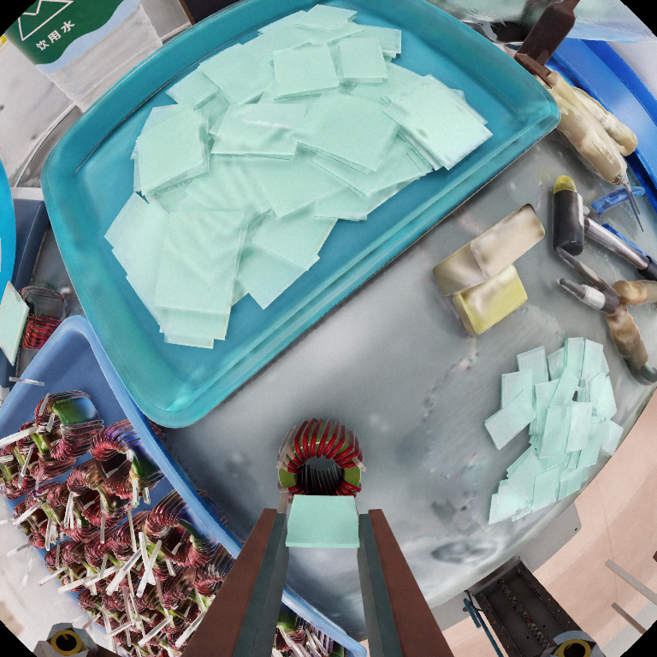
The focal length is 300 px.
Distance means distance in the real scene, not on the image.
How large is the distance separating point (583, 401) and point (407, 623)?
21.2cm

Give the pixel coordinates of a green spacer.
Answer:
(310, 516)

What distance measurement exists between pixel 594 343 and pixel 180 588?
329 millimetres

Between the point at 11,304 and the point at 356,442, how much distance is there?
0.816ft

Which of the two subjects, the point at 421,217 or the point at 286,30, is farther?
the point at 286,30

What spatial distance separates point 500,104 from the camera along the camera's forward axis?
0.16m

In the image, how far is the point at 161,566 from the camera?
12.5 centimetres

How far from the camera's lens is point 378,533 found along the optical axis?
0.07 metres

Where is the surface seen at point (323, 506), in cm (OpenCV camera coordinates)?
(-0.2, 6.6, 10.0)

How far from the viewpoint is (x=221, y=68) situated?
0.15 meters

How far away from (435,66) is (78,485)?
0.39m

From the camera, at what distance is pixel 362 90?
15.4 cm

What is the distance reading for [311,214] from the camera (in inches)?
6.16

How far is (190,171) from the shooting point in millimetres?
152

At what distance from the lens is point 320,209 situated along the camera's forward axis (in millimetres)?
155

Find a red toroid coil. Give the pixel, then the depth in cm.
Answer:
(347,457), 13.0 cm

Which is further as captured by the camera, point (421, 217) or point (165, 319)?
point (165, 319)

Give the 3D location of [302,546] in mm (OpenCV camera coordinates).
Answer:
(-8, 66, 75)
